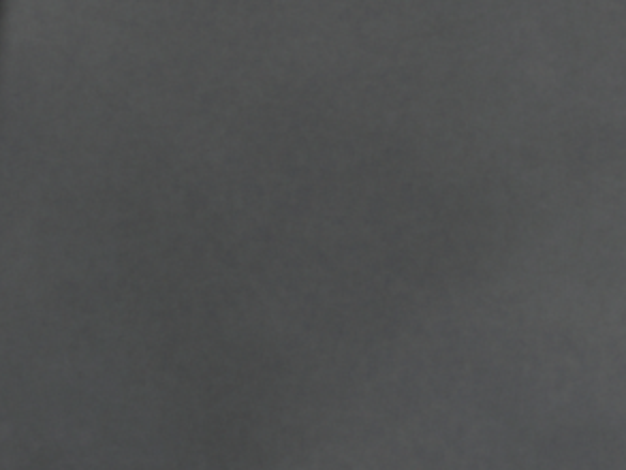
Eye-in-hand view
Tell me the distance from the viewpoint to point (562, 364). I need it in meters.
0.32 meters
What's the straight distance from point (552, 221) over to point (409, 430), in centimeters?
10 centimeters
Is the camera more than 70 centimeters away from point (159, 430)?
no
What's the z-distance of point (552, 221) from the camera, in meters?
0.31 meters
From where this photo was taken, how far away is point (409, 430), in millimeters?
318 millimeters
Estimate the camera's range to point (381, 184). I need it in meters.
0.31 meters
